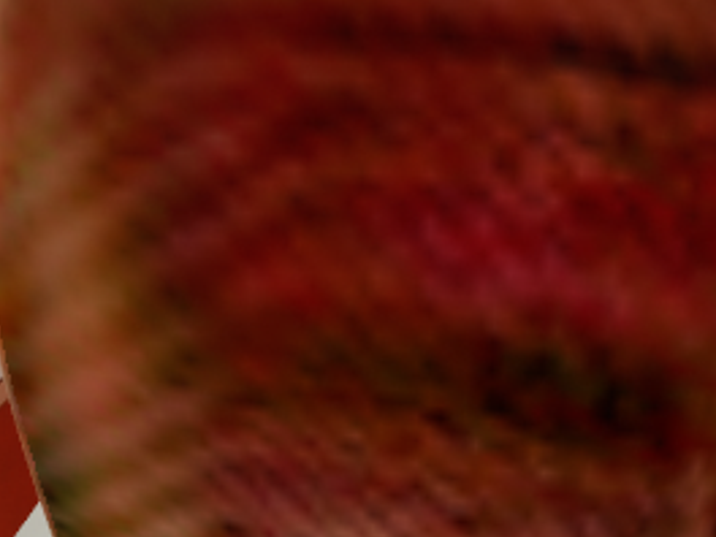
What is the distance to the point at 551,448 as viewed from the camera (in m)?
0.039

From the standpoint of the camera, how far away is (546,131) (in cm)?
3.4

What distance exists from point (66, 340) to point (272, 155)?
0.019 metres

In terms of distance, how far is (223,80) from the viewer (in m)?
0.036

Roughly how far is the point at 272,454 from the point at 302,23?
26mm

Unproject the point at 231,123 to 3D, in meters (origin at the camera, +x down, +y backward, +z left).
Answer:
(-0.008, -0.037, 0.007)

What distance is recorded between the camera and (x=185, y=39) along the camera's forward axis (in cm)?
3.6

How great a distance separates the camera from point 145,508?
0.044 meters

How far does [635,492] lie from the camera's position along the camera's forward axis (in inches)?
1.52

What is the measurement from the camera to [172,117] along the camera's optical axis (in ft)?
0.121

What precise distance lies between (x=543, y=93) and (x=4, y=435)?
0.178 ft

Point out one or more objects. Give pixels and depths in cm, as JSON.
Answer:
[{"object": "red taped box", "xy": [240, 196], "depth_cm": 3.8}]

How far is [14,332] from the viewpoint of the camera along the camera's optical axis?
0.042 meters

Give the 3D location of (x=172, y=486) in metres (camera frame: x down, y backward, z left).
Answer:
(0.015, -0.043, 0.013)
